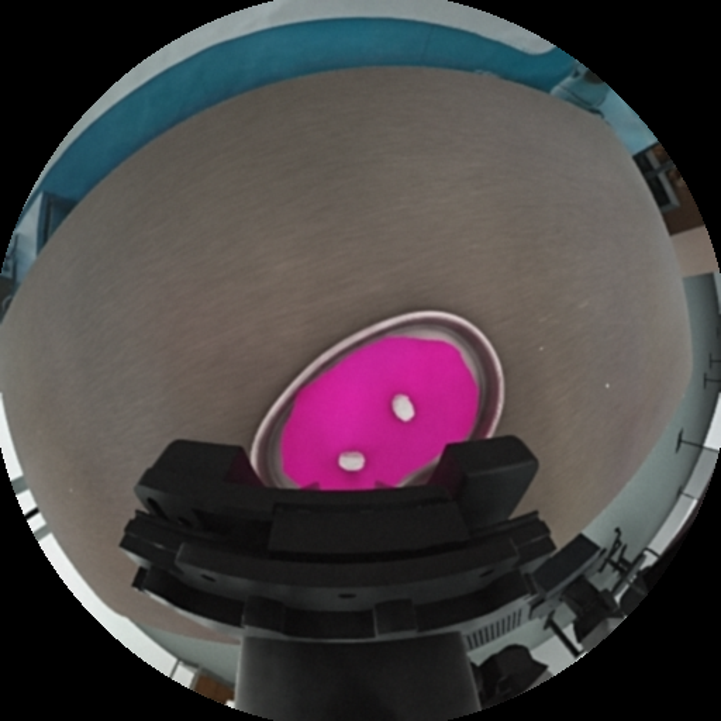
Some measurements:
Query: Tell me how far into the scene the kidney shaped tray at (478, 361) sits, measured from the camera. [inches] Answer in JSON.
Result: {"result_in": 7.2}
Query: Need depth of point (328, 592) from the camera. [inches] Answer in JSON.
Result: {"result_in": 0.9}
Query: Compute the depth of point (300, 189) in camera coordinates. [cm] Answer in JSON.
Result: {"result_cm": 17.2}
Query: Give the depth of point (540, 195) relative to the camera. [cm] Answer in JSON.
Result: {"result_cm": 18.8}
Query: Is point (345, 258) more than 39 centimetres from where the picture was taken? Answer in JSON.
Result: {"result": false}
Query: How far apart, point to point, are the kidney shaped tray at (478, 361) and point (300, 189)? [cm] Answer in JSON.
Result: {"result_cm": 19.8}
